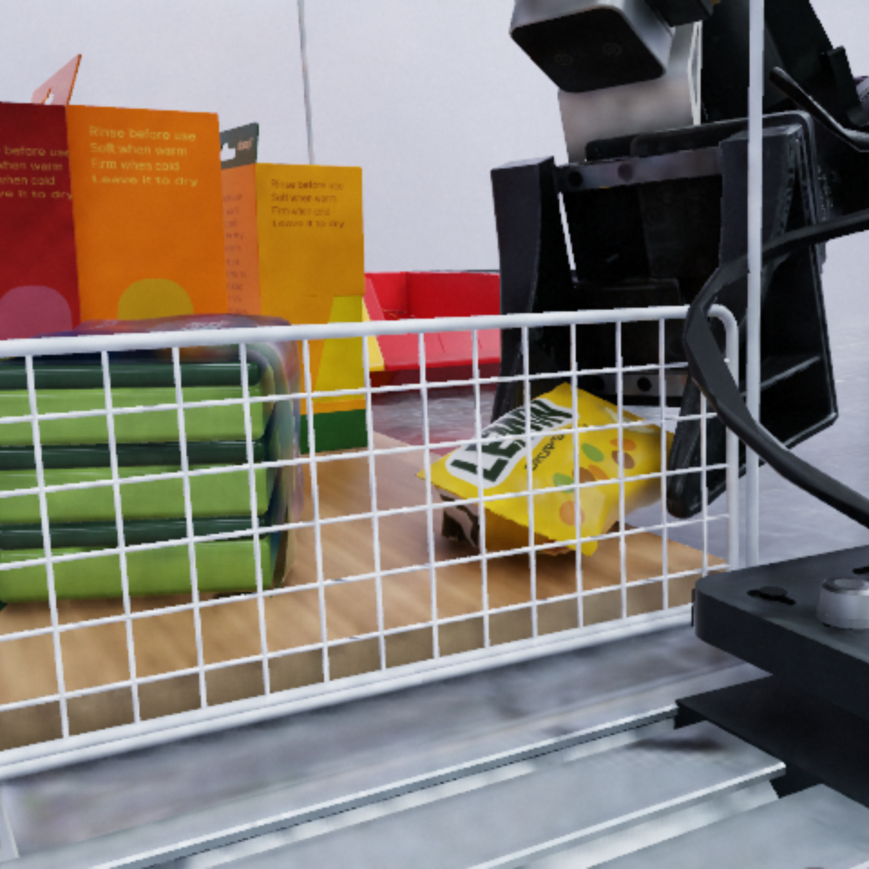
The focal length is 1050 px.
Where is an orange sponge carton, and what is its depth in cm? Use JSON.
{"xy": [131, 247], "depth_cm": 36.9}
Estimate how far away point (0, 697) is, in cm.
19.9
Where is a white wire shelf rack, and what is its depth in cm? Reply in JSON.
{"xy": [100, 694], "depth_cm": 20.4}
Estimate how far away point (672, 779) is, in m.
0.190
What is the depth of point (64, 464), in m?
0.244
